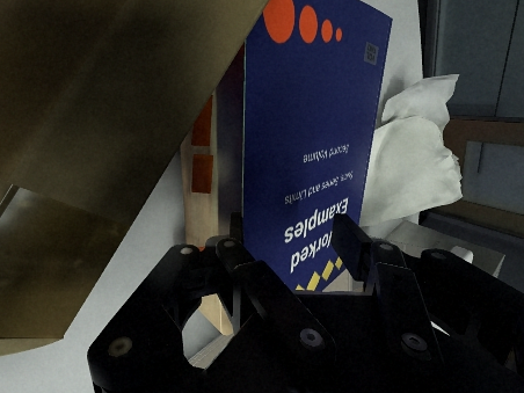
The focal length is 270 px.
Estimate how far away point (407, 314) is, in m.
0.075
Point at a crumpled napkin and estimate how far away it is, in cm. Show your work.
Position in the image: (429, 97)
Endpoints: (395, 96), (447, 108)
Size in the image = sqrt((447 - 395)^2 + (108 - 96)^2) = 53 px
True size ≈ 6.1 cm
Distance = focal length * true size / size in the image = 270 * 6.1 / 53 = 31.1 cm
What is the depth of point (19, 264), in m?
0.091
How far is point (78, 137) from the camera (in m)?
0.089
